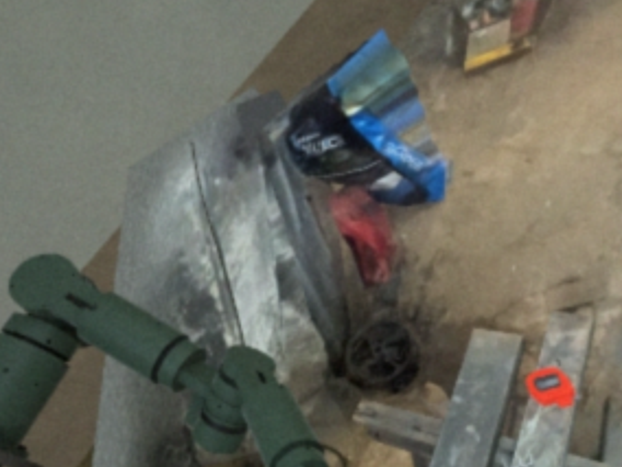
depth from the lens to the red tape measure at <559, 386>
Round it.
90 centimetres
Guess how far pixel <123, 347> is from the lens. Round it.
80 centimetres
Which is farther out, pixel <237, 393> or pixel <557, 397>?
Pixel <557, 397>
